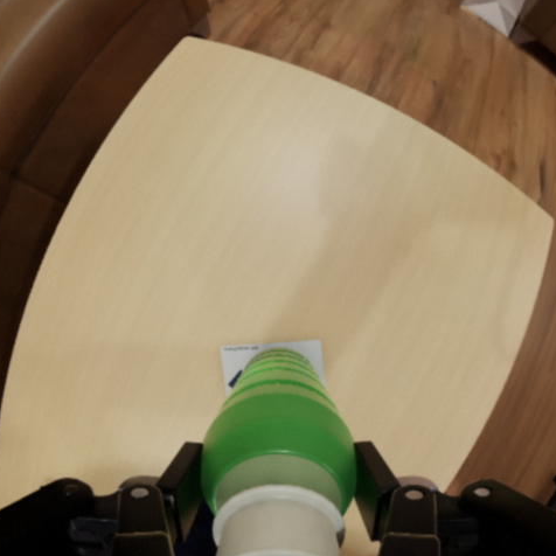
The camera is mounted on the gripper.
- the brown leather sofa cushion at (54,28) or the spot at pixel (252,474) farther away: The brown leather sofa cushion at (54,28)
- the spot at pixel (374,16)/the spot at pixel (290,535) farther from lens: The spot at pixel (374,16)
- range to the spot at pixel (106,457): 10.1 in
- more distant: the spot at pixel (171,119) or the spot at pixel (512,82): The spot at pixel (512,82)
